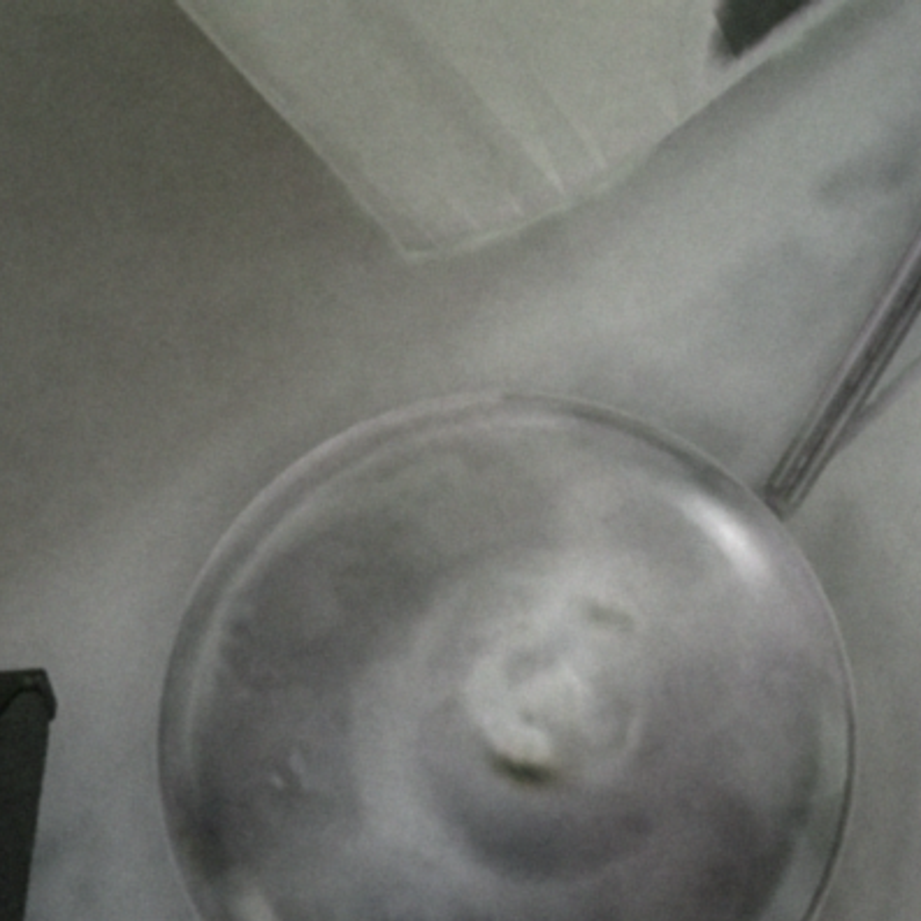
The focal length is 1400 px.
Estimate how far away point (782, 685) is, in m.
0.130
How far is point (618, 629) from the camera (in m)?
0.130
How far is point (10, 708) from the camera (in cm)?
12.0
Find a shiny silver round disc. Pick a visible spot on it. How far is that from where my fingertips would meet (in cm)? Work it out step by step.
Where the fingertips would meet: at (511, 685), depth ≈ 12.9 cm
Shiny silver round disc: at (379, 648), depth ≈ 12.9 cm
Ahead = object depth − fingertip depth = 12.9 − 12.9 = 0.0 cm
Right of the fingertips ≈ -1.2 cm
Down from the fingertips ≈ -0.3 cm
Straight-line distance = √(ahead² + right² + down²) = √(0.0² + (-1.2)² + (-0.3)²) = 1.2 cm
